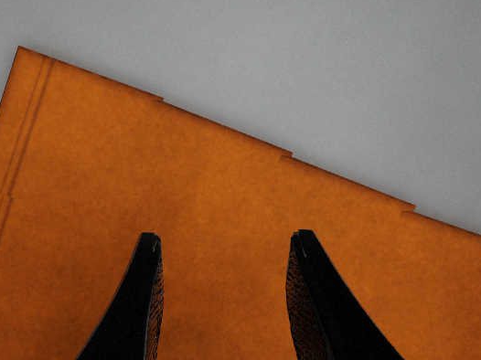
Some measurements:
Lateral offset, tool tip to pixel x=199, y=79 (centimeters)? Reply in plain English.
The left/right displacement of pixel x=199, y=79 relative to the tool tip is 0.8 centimeters left.

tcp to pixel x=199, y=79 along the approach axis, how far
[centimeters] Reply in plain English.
Looking down the gripper's axis, the fingertips are behind pixel x=199, y=79 by 12.4 centimeters.

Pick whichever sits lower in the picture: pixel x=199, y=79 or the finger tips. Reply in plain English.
The finger tips are lower in the picture.

